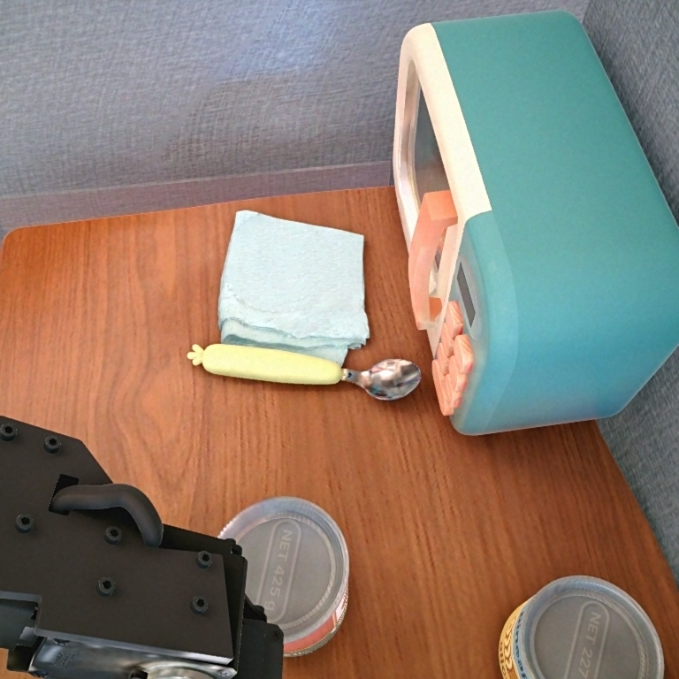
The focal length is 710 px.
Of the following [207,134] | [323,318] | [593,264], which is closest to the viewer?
[593,264]

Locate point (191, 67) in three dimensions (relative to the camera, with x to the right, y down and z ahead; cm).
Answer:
(-11.8, -21.7, 56.7)

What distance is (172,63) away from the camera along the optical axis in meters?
0.57

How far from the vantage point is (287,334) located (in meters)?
0.48

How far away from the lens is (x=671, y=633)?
39.1cm

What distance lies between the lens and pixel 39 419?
45.7 centimetres

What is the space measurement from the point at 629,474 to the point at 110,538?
37.5 centimetres

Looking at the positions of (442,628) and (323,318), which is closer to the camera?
(442,628)

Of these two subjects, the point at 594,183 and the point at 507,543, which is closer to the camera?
the point at 594,183

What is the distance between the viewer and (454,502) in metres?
0.43

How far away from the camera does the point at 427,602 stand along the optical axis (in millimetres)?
400

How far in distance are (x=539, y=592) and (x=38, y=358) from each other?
34.7 centimetres

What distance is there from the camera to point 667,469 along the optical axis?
408 millimetres

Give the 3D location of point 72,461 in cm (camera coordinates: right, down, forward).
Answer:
(-7.0, 3.2, 18.6)

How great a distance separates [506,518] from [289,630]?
0.527 feet

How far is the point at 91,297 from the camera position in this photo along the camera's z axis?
502 millimetres

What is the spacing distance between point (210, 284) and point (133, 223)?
3.30 inches
